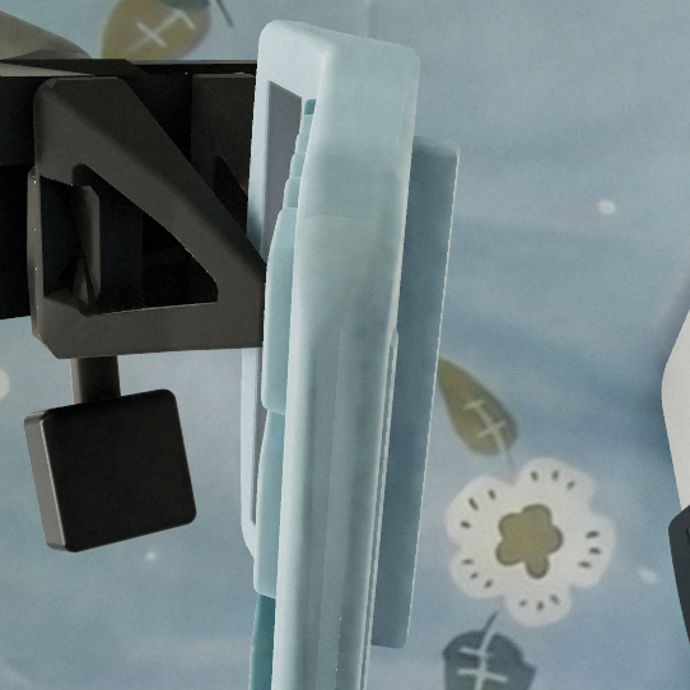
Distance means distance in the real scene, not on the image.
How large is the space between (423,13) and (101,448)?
0.28 metres

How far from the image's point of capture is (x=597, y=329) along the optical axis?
26.40 inches

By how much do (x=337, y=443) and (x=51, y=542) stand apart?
0.25m

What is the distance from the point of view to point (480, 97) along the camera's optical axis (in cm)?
55.5

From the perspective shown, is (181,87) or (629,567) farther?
(629,567)

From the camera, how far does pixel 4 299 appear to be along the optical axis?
30.4 centimetres

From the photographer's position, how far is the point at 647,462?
690 millimetres

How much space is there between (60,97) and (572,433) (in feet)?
1.53

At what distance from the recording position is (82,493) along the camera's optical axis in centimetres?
33.1

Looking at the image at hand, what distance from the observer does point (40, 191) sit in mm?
271

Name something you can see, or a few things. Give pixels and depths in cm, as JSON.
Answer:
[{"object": "light blue calculator", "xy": [352, 288], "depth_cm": 10.1}]

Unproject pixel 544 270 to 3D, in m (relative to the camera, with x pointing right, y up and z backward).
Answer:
(0.111, 0.041, -0.637)

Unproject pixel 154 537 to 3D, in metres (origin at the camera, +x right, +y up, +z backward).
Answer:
(-0.104, -0.106, -0.633)

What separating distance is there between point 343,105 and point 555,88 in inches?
17.12

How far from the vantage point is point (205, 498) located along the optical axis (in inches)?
26.02

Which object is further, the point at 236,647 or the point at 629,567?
the point at 629,567

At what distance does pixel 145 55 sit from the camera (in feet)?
1.76

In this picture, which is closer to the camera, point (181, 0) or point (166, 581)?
point (181, 0)
